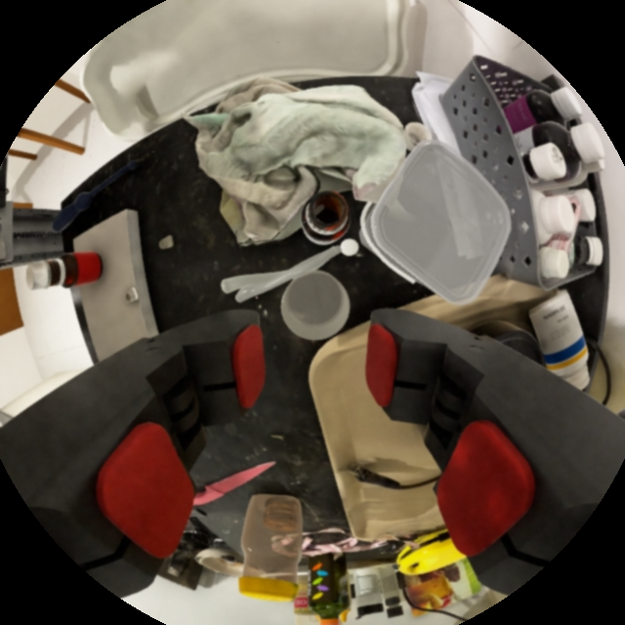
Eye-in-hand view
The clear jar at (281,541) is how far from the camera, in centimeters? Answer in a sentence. The clear jar at (281,541) appears at a camera distance of 18.2 centimeters.
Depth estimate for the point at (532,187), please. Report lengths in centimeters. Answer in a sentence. The camera is separated from the point at (532,187) by 12.4 centimeters.
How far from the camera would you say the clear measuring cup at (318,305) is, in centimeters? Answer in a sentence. In this image, the depth of the clear measuring cup at (318,305) is roughly 16.1 centimeters.
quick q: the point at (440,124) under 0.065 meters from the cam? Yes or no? No.
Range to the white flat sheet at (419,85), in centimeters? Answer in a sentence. In this image, the depth of the white flat sheet at (419,85) is roughly 13.9 centimeters.
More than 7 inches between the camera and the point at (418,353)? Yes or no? No.
